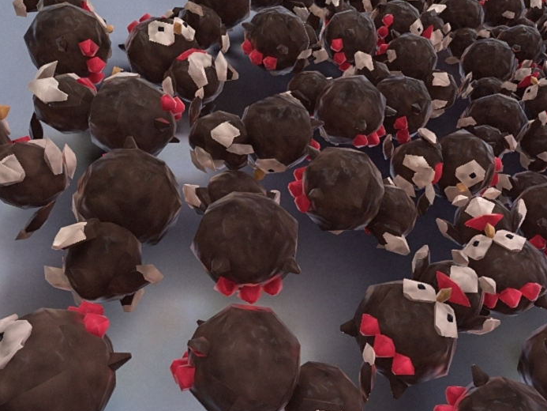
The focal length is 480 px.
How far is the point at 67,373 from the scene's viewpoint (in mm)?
74

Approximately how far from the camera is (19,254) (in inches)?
4.20

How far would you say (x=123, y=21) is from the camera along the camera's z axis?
173mm

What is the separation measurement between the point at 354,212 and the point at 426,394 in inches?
1.78

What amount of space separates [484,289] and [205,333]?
0.215ft

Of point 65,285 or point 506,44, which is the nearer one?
point 65,285

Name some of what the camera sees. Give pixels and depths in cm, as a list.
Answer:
- bird figurine (120, 111): 11.3 cm

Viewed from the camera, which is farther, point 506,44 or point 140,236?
point 506,44

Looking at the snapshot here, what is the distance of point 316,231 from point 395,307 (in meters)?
0.039

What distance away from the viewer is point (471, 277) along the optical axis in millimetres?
109

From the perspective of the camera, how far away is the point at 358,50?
0.585 ft

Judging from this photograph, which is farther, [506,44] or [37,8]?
[506,44]

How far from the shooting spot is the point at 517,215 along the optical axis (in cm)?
13.2

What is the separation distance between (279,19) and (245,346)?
11.1cm

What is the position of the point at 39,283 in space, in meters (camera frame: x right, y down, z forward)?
(-0.050, 0.016, 0.104)

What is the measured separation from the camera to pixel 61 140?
0.130m

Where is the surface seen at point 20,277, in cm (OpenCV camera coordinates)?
(-5.3, 1.5, 10.4)

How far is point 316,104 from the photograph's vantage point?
147mm
